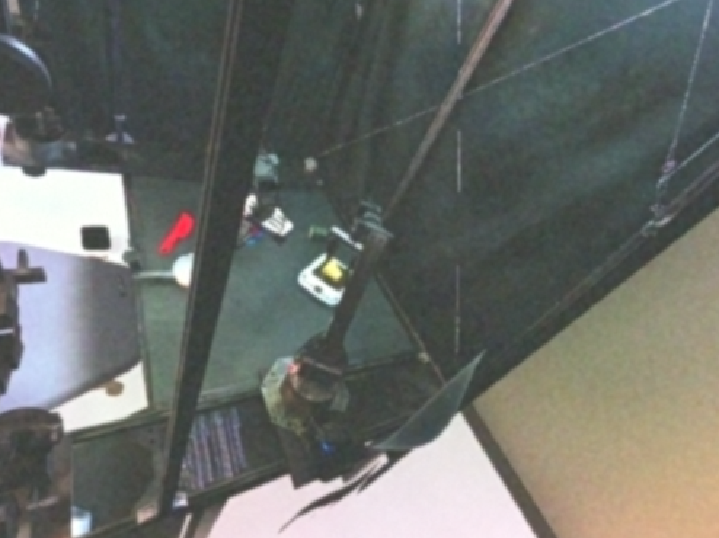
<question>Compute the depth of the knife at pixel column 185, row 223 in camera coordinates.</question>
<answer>roughly 3.8 ft</answer>
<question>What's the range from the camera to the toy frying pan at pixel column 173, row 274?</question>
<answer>roughly 3.2 ft</answer>
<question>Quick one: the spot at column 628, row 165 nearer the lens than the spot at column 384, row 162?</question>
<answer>yes</answer>
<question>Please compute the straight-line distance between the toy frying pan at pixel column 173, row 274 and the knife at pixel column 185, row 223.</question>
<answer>roughly 0.8 ft</answer>
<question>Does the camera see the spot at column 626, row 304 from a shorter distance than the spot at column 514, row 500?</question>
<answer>yes</answer>
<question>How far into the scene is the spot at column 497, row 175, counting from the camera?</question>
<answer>roughly 3.0 ft</answer>
